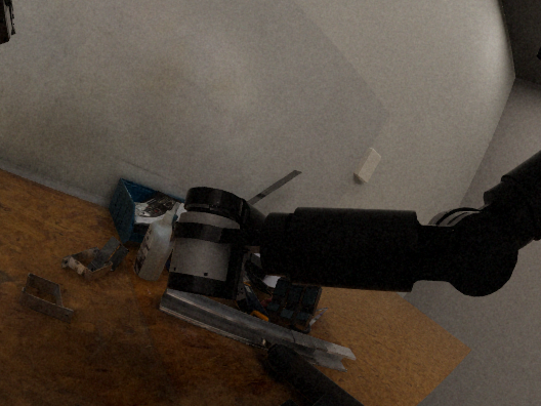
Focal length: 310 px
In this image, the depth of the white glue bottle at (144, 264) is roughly 44.9 cm.
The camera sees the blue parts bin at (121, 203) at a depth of 56.6 cm.
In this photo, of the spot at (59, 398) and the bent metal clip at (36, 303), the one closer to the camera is the spot at (59, 398).
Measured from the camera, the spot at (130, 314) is 35.8 cm away.
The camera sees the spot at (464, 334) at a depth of 161.4 cm.
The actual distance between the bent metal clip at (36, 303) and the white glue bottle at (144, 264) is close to 20.5 cm.
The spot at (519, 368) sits 127.1 cm from the camera.
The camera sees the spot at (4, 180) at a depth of 42.6 cm.
